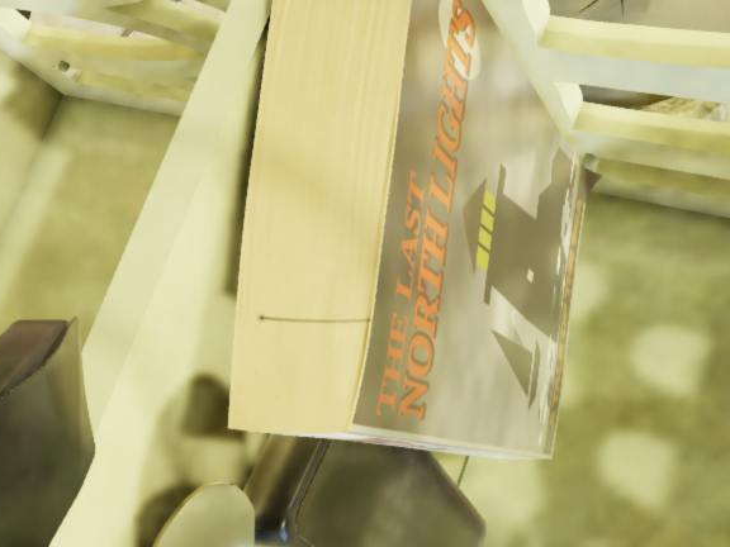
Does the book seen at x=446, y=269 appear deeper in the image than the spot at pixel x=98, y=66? no
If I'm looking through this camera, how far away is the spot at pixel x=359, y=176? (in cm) about 18 cm
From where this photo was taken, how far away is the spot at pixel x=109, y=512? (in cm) about 19 cm
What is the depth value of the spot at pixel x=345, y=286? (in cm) about 17 cm
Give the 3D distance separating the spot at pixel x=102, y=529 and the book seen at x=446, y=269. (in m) about 0.09 m
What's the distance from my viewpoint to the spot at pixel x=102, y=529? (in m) about 0.19 m
